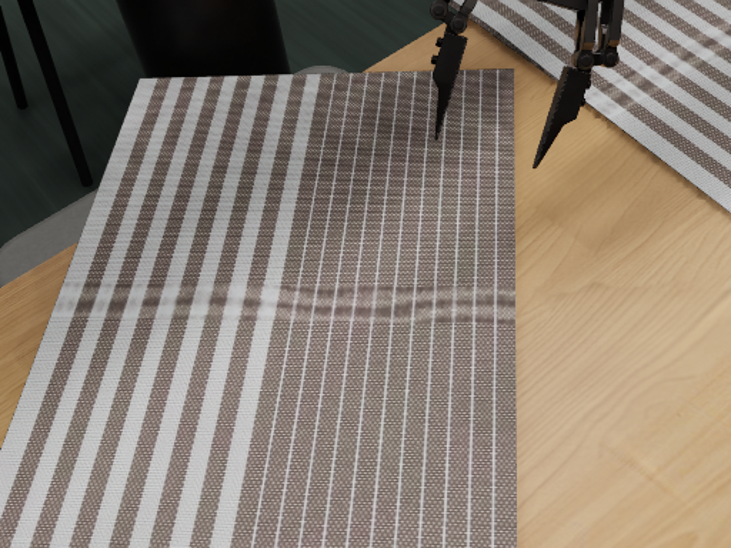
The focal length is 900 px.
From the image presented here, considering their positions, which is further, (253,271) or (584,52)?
(253,271)

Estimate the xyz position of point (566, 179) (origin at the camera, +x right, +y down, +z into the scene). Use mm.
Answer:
(138, -65, 617)

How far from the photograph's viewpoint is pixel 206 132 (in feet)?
2.249

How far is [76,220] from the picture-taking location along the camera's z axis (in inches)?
45.24

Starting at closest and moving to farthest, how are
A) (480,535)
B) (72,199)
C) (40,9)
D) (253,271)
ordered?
(480,535) → (253,271) → (72,199) → (40,9)

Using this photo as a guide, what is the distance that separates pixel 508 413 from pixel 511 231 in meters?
0.135

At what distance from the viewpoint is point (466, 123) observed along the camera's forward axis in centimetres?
65.9

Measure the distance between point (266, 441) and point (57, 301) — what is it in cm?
18.7

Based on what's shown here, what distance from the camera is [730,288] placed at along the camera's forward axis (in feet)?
1.793

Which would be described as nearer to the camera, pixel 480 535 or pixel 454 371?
pixel 480 535

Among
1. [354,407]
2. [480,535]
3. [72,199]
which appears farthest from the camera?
[72,199]

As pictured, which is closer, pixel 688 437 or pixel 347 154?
pixel 688 437

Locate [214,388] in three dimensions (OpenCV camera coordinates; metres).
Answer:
(-0.091, 0.070, 0.542)

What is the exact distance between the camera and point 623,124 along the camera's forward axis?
63.5 cm

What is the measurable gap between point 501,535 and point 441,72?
9.98 inches

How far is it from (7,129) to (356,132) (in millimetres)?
1228

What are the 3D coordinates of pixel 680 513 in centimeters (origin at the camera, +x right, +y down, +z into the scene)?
(16.4, 12.4, 46.6)

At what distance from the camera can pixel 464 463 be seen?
0.494m

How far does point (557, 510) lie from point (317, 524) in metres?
0.128

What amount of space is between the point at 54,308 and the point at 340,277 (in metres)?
0.191

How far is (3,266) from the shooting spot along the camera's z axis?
1114mm

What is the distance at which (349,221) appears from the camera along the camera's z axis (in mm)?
613

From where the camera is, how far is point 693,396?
506 mm
